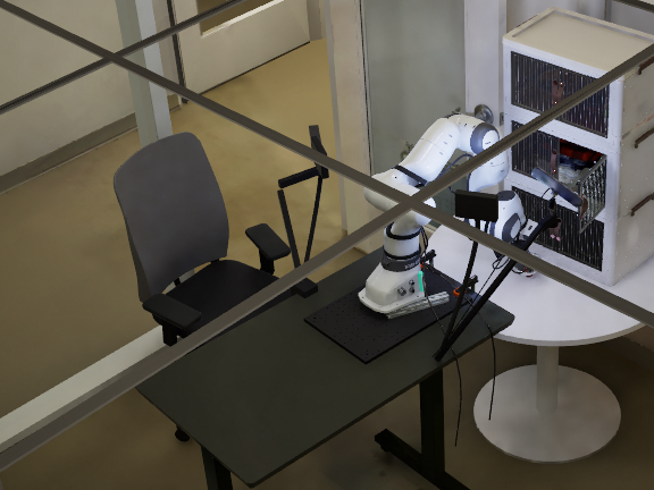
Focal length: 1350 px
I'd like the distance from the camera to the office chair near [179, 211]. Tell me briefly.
16.8 ft.
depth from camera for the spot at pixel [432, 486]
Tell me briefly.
Somewhere near 16.2 ft.
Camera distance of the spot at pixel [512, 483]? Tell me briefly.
About 16.1 ft.
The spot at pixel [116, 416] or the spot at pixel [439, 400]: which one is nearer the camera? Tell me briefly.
I'd say the spot at pixel [439, 400].
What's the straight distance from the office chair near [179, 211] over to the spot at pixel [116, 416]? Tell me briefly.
About 3.0 ft, straight-line.
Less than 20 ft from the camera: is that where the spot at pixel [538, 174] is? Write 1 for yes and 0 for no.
1
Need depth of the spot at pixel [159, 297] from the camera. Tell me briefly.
About 16.2 ft.
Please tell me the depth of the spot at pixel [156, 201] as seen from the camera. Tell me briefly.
Looks like 16.5 ft.
